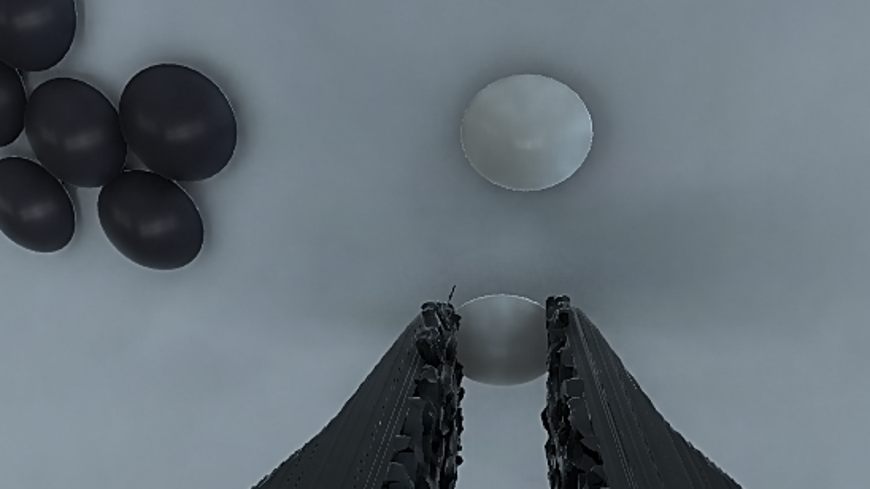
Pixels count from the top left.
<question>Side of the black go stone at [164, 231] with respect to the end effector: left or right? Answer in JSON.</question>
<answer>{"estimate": "left"}</answer>
